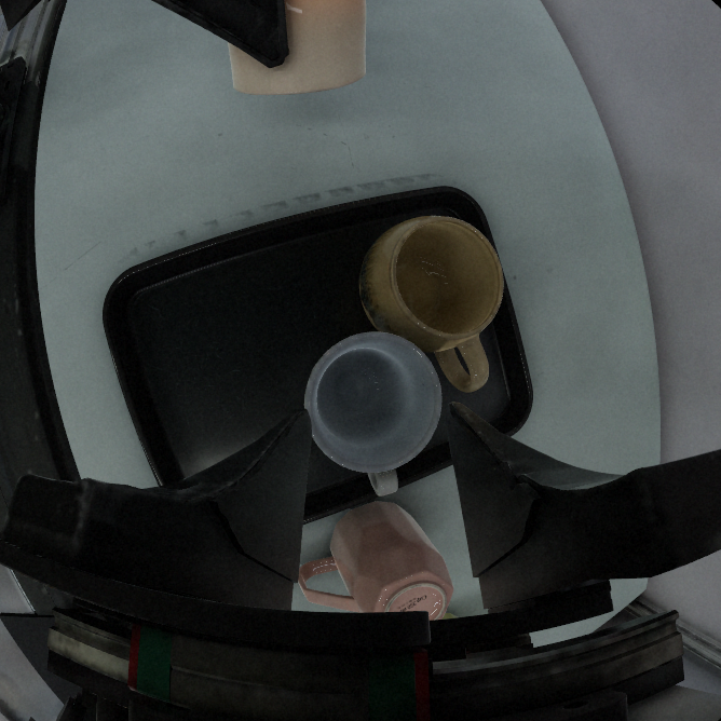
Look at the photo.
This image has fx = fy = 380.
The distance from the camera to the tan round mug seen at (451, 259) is 0.31 metres.
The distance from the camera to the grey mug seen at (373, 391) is 0.30 metres.
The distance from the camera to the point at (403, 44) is 0.32 metres.
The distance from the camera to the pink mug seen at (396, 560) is 0.24 metres.
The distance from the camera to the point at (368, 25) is 0.31 metres.
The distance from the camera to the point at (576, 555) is 0.05 metres.
